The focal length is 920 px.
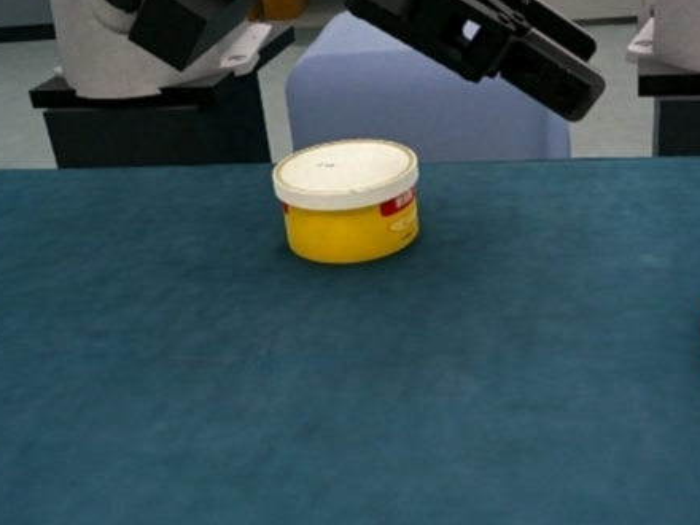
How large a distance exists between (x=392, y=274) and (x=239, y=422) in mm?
126

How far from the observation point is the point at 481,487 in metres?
0.308

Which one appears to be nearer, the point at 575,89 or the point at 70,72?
the point at 575,89

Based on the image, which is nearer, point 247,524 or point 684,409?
point 247,524

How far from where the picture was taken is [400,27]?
32.9 cm

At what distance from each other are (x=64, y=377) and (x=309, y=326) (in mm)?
108

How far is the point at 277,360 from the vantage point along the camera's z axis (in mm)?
393

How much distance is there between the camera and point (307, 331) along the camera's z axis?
16.19 inches

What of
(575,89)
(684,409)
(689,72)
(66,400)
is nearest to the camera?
(684,409)

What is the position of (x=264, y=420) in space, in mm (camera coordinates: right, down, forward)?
(-33, 61, 356)

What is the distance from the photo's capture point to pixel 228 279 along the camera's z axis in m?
0.466

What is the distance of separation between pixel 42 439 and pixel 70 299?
0.383 feet

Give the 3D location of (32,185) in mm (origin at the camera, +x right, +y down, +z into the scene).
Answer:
(-212, -52, 621)

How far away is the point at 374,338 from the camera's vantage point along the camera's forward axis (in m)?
0.400

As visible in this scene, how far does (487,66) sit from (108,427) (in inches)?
7.95

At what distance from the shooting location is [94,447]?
35.3cm

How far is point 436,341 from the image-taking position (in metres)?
0.392
